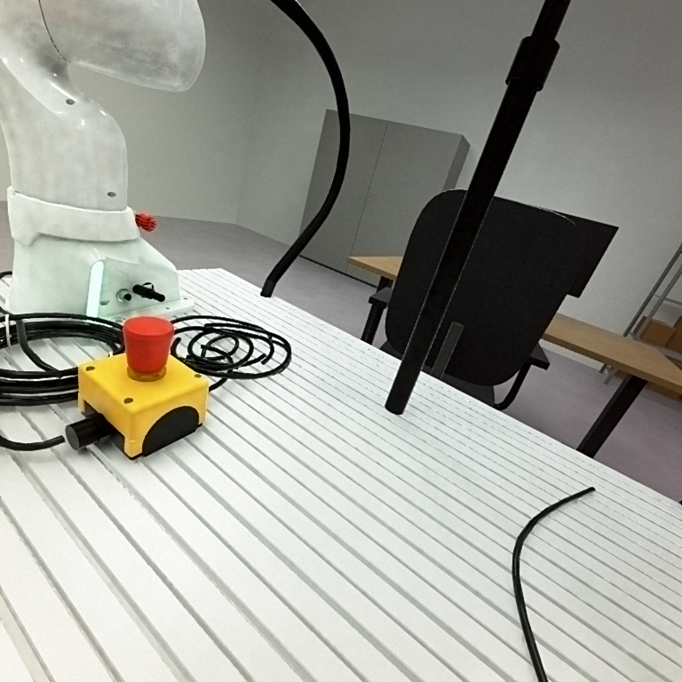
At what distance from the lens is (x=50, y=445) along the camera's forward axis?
257 mm

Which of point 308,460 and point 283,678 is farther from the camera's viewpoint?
point 308,460

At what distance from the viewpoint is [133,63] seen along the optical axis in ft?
1.15

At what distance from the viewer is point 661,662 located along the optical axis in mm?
250

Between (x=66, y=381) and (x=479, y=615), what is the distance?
0.39m

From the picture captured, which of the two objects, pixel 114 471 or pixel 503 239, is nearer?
pixel 114 471

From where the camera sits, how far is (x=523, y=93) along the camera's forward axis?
0.31 meters

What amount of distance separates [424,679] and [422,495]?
0.14 metres

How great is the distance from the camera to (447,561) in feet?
0.90

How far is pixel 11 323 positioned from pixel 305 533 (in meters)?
0.41

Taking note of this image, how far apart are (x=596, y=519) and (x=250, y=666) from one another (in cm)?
37.2

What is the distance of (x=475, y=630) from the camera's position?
0.23 m

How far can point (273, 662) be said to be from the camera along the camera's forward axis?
0.624 feet

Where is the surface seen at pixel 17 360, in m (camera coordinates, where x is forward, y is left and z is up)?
(0.346, 0.323, -0.020)

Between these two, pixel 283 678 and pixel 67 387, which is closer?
pixel 283 678

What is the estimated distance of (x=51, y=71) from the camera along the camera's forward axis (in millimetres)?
354

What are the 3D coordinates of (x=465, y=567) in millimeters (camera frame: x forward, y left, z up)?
(276, -99, -180)
